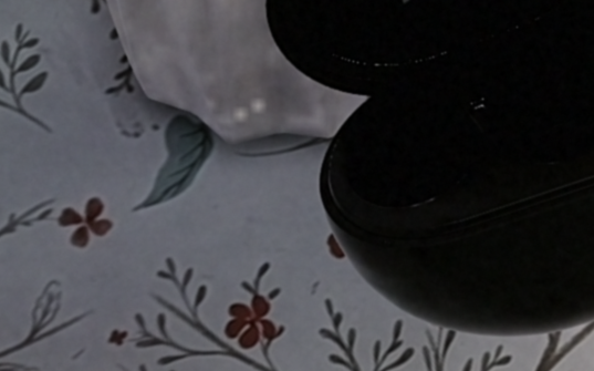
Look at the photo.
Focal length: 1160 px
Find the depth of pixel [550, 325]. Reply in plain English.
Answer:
Estimated at 4.4 inches.
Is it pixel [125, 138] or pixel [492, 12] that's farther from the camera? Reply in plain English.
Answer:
Looks like pixel [125, 138].
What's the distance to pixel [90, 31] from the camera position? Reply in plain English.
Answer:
About 12.6 inches from the camera.
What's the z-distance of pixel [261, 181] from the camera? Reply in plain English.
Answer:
Roughly 11.8 inches.
